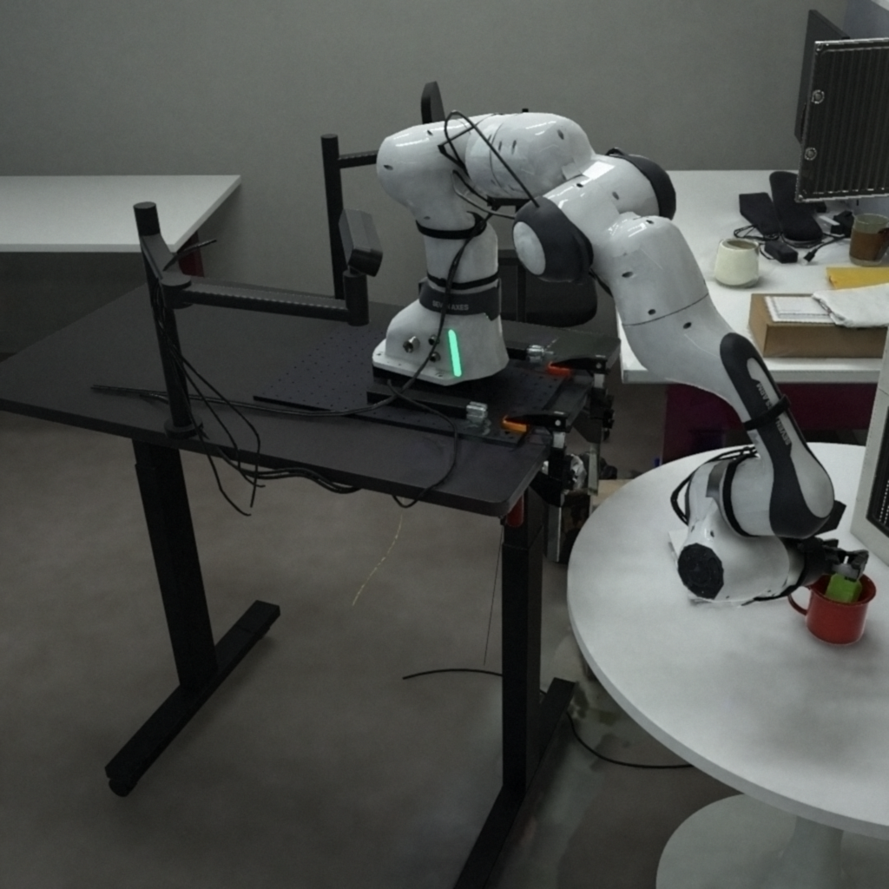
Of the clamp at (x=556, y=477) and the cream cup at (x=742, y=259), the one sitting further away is the cream cup.
